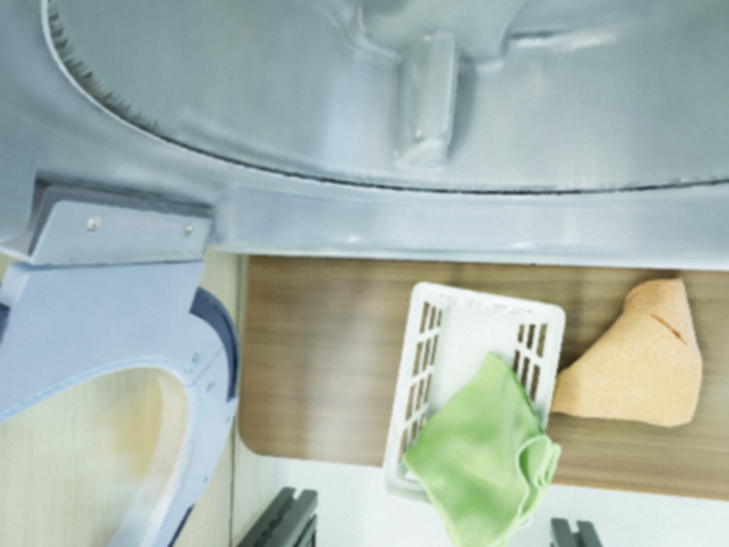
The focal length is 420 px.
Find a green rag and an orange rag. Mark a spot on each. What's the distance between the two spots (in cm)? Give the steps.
Green rag: at (487, 436), depth ≈ 29.5 cm
Orange rag: at (621, 381), depth ≈ 29.7 cm
Offset across the image ≈ 10.1 cm
Depth offset = 29.7 − 29.5 = 0.2 cm
Straight-line distance = √(offset across the image² + depth offset²) = √(10.1² + 0.2²) = 10.1 cm
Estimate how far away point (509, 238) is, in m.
0.256
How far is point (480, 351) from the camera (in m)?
0.337
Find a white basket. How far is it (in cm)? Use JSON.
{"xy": [477, 326], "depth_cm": 33.8}
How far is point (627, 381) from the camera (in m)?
0.296
